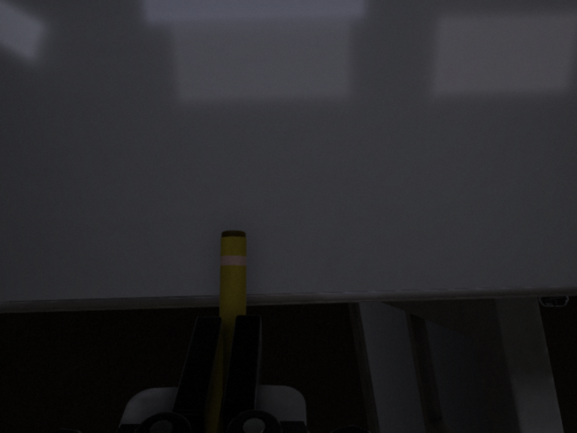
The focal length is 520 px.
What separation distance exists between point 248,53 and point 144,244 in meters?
0.086

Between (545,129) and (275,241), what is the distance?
11.5 cm

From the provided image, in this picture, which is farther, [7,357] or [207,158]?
[7,357]

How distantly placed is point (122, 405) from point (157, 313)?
229mm

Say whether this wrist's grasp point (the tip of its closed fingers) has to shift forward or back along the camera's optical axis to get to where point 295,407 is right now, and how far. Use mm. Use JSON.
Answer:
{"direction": "back", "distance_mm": 34}

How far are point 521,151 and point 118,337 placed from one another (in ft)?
3.958

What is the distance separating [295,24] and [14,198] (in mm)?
130

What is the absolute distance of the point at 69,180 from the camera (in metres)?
0.204

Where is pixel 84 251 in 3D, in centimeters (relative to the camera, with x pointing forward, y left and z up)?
(20.2, 7.9, -1.3)

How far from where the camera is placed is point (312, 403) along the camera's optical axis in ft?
4.069

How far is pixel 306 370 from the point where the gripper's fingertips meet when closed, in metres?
1.144

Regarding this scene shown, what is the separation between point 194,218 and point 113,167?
3.8cm

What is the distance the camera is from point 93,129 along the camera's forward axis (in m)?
0.206

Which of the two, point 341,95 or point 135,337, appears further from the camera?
point 135,337

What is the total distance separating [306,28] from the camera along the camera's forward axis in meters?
0.210

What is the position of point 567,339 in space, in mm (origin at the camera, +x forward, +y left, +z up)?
(1254, -669, -294)

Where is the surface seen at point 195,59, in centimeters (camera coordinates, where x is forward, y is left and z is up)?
(20.9, 3.7, 6.3)

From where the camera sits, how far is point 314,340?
4.117 ft

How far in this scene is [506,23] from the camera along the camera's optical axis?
21.0 cm

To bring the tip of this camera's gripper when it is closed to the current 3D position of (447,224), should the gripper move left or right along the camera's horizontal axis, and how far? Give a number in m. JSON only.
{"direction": "right", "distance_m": 0.078}

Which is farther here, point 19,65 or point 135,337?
point 135,337

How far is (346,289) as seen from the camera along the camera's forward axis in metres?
0.200

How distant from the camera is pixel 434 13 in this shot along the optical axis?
211 mm

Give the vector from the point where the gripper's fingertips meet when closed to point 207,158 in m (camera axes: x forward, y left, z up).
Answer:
(0.051, 0.015, 0.060)

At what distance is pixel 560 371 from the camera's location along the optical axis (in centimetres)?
124.6
